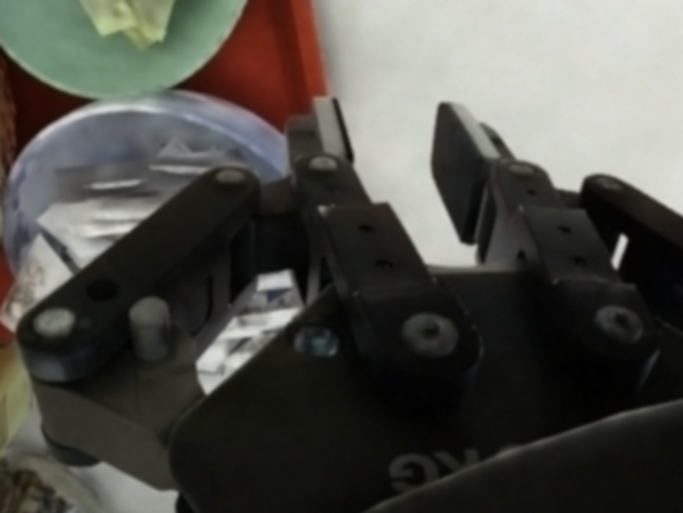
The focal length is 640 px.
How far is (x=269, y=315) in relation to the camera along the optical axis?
0.239m

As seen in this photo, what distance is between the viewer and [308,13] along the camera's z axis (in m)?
0.243

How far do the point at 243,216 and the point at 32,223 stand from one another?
19.8 cm

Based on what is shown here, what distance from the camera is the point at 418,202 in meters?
0.306

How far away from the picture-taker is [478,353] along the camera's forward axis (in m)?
0.072

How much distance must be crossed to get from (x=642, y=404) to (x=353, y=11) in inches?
8.61

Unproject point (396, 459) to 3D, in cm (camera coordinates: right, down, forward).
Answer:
(0.6, 2.3, 6.9)

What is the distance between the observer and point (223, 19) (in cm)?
22.4

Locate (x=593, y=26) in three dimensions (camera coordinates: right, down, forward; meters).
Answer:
(0.111, -0.094, 0.250)

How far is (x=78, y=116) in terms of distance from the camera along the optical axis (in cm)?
21.2

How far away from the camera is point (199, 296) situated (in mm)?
105

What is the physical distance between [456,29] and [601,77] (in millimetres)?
70

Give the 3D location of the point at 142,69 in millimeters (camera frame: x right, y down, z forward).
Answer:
(-79, -74, 237)

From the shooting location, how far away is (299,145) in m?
0.142

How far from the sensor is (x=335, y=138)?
0.137 metres
